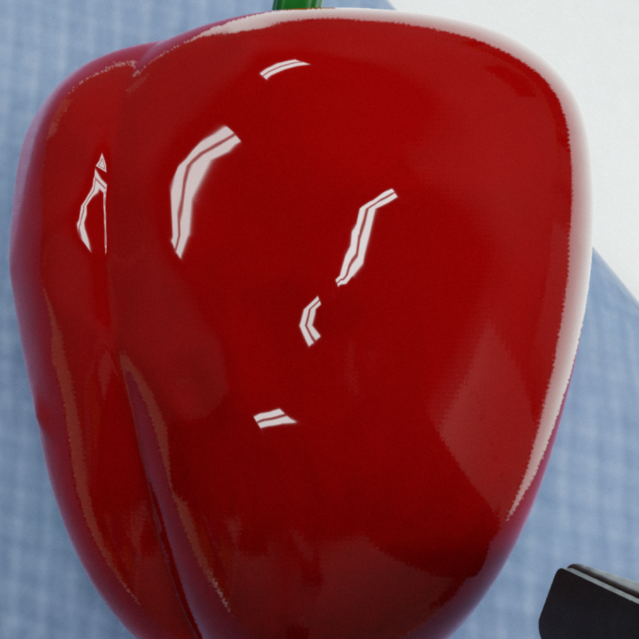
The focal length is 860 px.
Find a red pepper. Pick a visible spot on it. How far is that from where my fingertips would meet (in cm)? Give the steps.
Where the fingertips would meet: at (233, 593), depth ≈ 10.1 cm
Red pepper: at (307, 397), depth ≈ 8.8 cm
Forward = object depth - fingertip depth = 8.8 - 10.1 = -1.3 cm
Right of the fingertips ≈ 0.8 cm
Down from the fingertips ≈ -2.4 cm
Total distance = √(forward² + right² + down²) = √((-1.3)² + 0.8² + (-2.4)²) = 2.8 cm
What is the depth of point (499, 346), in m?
0.091
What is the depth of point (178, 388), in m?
0.092
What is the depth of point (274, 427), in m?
0.088
